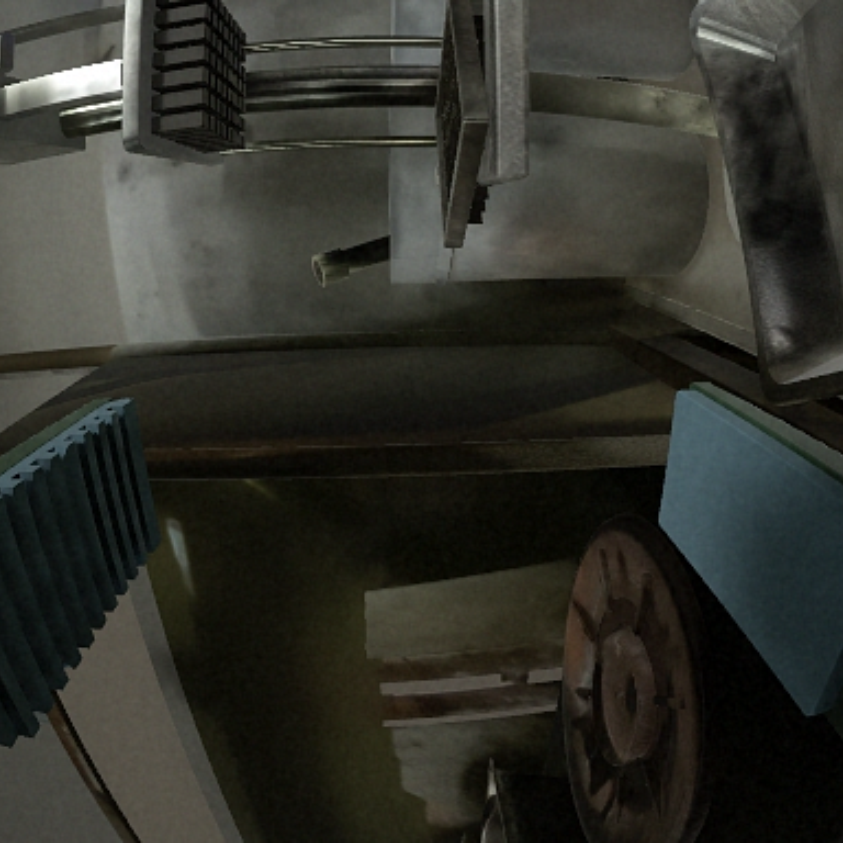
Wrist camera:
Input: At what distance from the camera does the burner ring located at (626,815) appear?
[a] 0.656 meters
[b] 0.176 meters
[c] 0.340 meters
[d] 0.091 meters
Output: [c] 0.340 meters
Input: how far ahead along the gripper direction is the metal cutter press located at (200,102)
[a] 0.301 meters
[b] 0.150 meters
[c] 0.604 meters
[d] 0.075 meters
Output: [b] 0.150 meters
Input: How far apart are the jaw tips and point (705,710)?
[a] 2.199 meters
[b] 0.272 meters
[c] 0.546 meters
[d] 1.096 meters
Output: [b] 0.272 meters
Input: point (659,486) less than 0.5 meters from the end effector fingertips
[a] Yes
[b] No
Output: [a] Yes
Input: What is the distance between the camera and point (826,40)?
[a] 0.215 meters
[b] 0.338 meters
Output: [a] 0.215 meters
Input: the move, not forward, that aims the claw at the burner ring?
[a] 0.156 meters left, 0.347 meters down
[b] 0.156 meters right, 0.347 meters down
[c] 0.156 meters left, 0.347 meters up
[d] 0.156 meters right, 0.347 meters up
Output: [b] 0.156 meters right, 0.347 meters down
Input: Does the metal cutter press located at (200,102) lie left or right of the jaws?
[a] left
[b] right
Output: [a] left
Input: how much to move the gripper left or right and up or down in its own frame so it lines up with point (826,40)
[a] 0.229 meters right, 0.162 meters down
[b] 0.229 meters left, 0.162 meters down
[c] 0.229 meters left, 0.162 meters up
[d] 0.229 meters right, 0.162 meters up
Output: [d] 0.229 meters right, 0.162 meters up
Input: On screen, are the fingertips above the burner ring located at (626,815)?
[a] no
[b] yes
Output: [b] yes
